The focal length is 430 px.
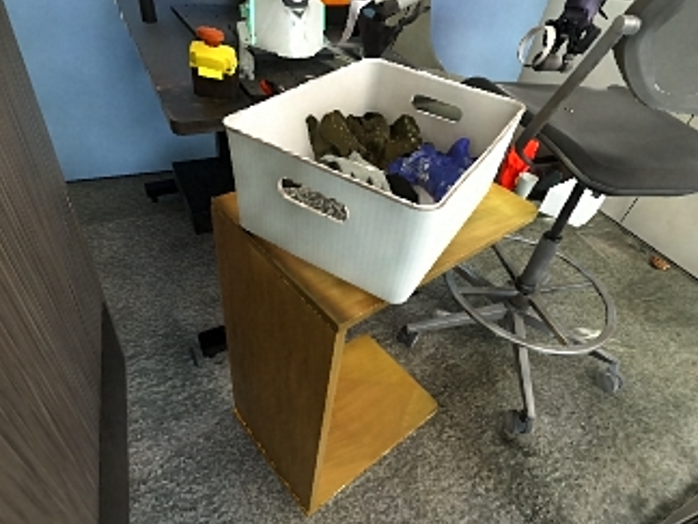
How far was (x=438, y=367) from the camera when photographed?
4.307 ft

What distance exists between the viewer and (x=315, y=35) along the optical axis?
88.6 centimetres

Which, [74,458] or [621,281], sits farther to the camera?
[621,281]

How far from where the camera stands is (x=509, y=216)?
0.73 metres

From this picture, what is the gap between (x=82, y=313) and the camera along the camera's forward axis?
0.81 metres

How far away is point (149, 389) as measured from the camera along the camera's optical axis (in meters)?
1.14

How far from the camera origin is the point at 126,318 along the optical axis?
51.34 inches

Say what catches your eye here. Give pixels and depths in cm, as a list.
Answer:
- yellow emergency stop button [216, 59]: 73.3 cm
- white plastic storage bin [410, 233]: 46.2 cm
- olive green cloth [337, 141]: 71.8 cm

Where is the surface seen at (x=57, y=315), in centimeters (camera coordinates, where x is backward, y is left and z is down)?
(-64.8, 42.7, 8.0)

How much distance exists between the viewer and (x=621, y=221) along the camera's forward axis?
2.09 metres

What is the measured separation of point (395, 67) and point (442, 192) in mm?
245

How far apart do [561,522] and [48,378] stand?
111.3 cm

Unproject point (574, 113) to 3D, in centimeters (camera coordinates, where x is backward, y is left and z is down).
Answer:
(-96.9, -51.5, -33.6)

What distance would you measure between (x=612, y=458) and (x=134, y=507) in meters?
1.21

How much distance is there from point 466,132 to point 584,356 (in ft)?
3.44

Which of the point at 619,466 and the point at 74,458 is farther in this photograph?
the point at 619,466

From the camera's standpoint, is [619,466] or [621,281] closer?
[619,466]

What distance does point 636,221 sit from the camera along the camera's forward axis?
6.662ft
